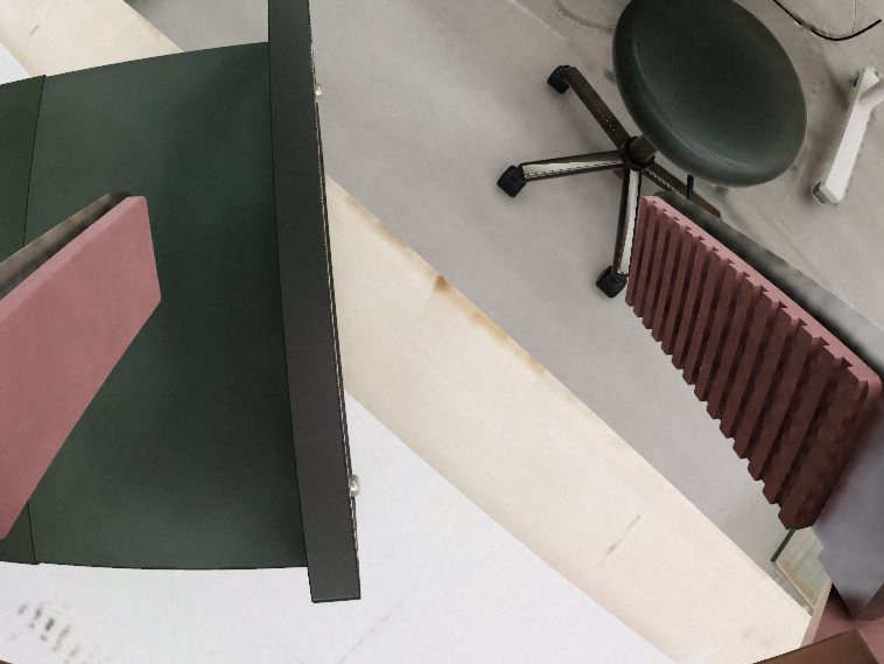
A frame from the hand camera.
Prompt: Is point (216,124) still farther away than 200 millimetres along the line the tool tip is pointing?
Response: no

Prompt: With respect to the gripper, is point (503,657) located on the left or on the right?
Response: right

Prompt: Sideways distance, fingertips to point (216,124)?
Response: 68 millimetres to the left

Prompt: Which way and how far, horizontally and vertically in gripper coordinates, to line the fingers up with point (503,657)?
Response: 74 millimetres to the right and 312 millimetres down

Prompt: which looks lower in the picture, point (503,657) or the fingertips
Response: point (503,657)

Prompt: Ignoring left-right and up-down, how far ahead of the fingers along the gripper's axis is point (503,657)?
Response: 82 millimetres

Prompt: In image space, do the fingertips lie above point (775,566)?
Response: yes

